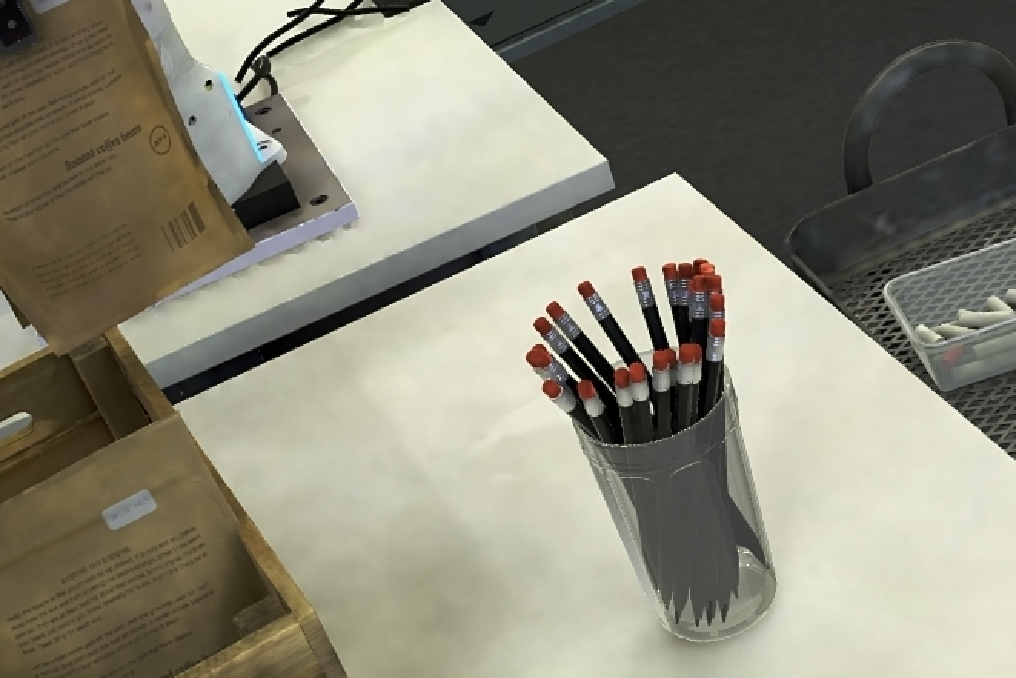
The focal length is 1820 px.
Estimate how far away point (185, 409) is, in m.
1.237
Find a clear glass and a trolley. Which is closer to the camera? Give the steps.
Clear glass: pixel (680, 526), depth ≈ 86.6 cm
Trolley: pixel (933, 197), depth ≈ 131.7 cm
Comparison: 86.6 < 131.7
Answer: clear glass
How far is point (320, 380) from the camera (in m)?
1.222
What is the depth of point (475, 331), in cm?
122.1
